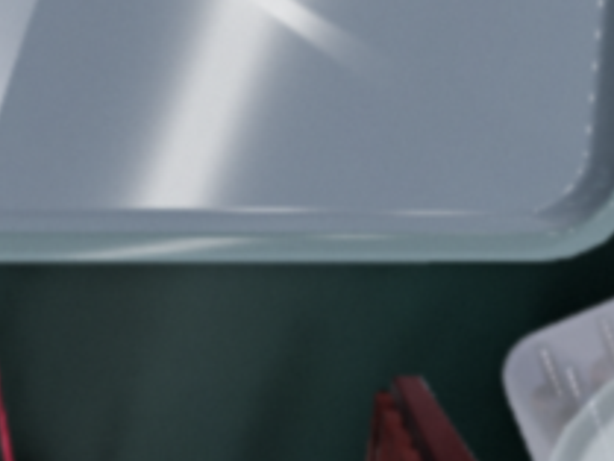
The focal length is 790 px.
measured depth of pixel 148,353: 152 mm
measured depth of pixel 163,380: 154 mm
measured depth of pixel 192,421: 156 mm
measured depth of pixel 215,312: 153 mm
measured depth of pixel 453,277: 161 mm
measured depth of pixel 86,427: 152 mm
